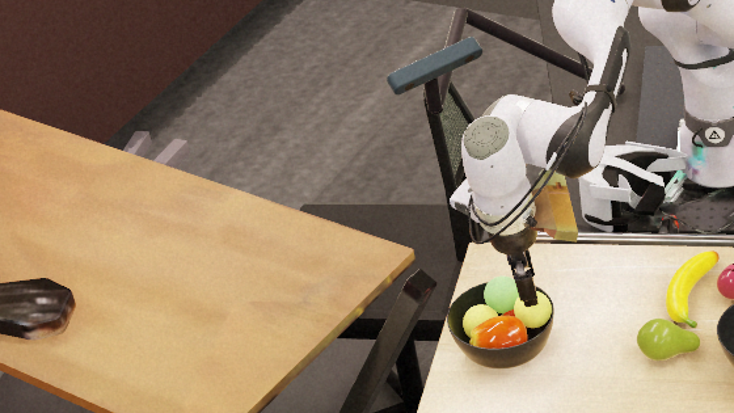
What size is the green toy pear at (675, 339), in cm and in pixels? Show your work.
True size ≈ 9.8 cm
Edge pixels: (637, 339), (699, 339)
Size in pixels = 699 − 637 = 62 px
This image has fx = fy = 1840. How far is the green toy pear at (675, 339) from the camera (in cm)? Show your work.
Distance = focal length × true size ÷ size in pixels = 1840 × 9.8 ÷ 62 = 290.8 cm
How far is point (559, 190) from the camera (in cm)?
279.0
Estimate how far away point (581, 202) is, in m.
3.41
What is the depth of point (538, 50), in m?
3.59
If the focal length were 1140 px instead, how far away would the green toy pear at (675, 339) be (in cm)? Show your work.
Distance = focal length × true size ÷ size in pixels = 1140 × 9.8 ÷ 62 = 180.2 cm
